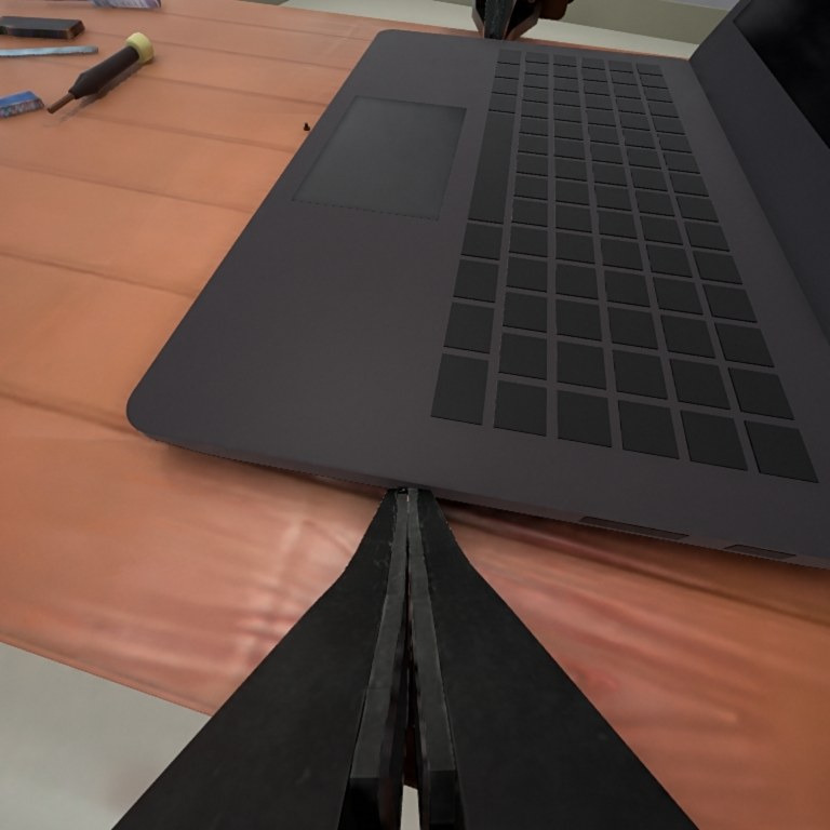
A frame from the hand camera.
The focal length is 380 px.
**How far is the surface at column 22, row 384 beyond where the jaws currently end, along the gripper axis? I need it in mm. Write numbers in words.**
Forty-two millimetres.

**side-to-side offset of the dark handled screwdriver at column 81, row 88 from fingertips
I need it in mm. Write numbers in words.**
Left by one hundred ninety-four millimetres.

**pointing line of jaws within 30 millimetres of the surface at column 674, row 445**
No.

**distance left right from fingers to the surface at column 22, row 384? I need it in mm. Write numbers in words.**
Left by one hundred twenty-nine millimetres.

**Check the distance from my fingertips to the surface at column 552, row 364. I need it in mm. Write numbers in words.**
Fifty-nine millimetres.

